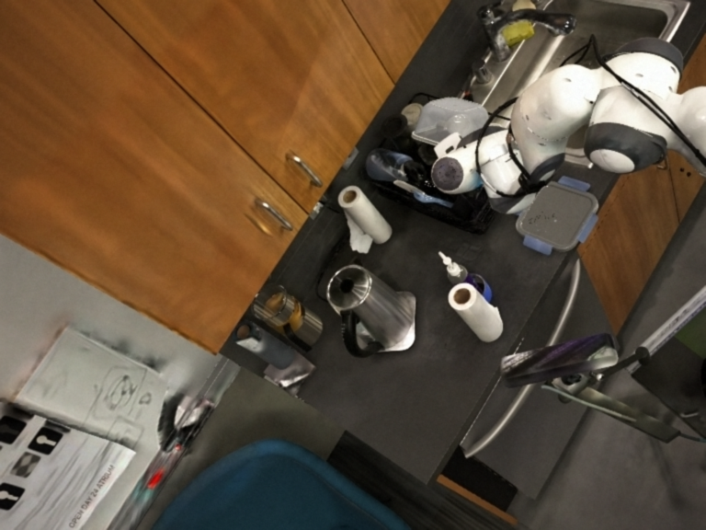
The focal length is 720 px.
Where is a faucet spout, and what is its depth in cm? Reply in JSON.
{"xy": [553, 26], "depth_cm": 184.7}
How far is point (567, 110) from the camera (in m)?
1.14
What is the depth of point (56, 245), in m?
1.11
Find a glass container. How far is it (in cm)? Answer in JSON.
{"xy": [282, 317], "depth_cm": 183.9}
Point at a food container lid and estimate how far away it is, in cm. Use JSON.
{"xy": [547, 224], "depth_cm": 180.5}
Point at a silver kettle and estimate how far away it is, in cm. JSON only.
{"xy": [390, 312], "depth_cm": 175.9}
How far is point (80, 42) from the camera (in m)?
1.02
